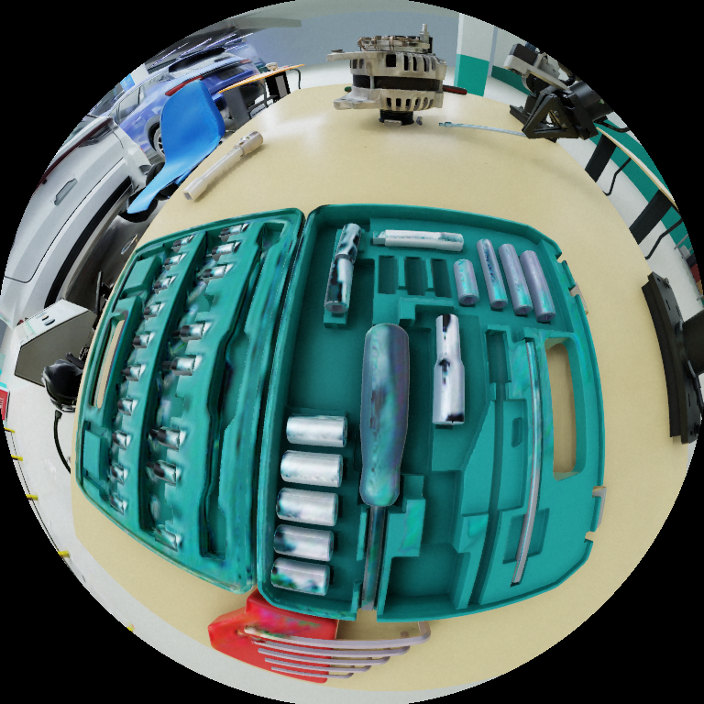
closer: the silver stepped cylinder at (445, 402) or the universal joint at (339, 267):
The silver stepped cylinder.
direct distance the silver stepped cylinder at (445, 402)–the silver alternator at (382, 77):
14.9 inches.
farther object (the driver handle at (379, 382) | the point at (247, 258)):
The point at (247, 258).
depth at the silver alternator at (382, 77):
6.6 inches.
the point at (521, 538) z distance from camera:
3.1 inches.
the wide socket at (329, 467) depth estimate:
3.9 inches.
